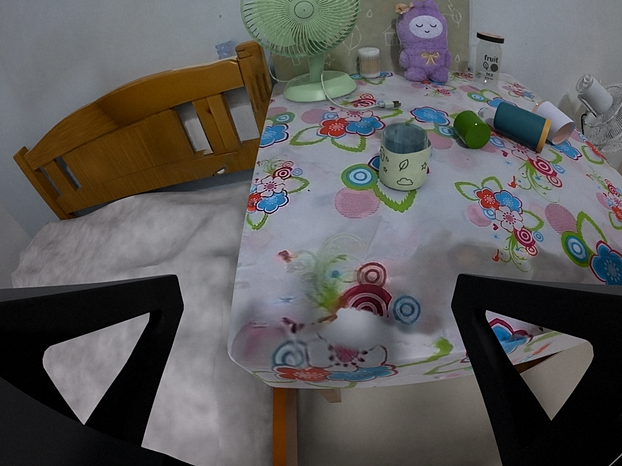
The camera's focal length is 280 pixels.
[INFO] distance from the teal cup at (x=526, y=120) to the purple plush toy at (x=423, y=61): 329 mm
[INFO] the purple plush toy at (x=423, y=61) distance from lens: 568 mm
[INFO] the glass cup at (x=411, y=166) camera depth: 323 mm
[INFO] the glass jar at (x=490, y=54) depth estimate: 484 mm
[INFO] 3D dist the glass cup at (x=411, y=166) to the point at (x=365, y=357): 226 mm
